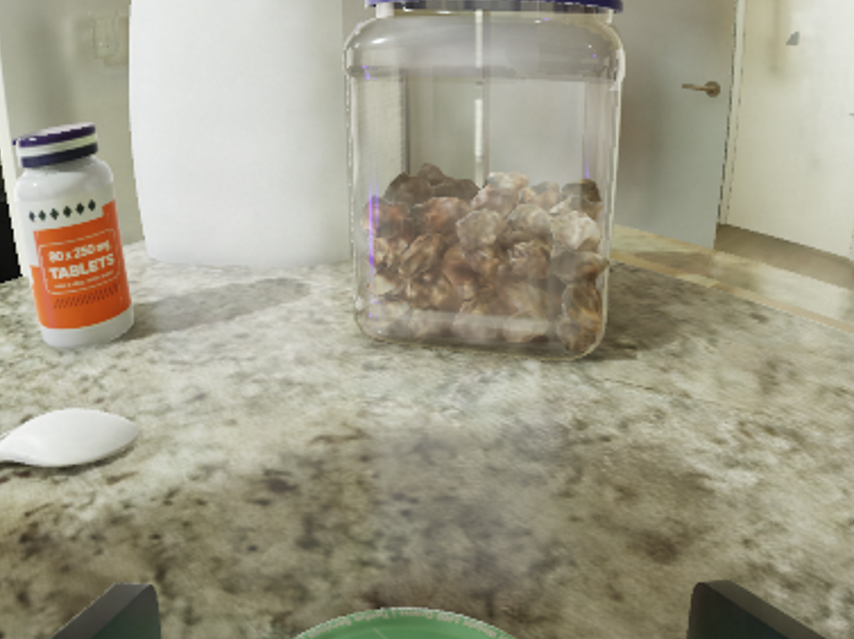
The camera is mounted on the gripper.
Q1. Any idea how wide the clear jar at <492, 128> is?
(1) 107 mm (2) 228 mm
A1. (1)

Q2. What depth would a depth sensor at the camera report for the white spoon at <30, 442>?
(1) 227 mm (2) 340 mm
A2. (1)

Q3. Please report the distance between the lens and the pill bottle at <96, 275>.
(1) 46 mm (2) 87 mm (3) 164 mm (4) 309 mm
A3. (4)

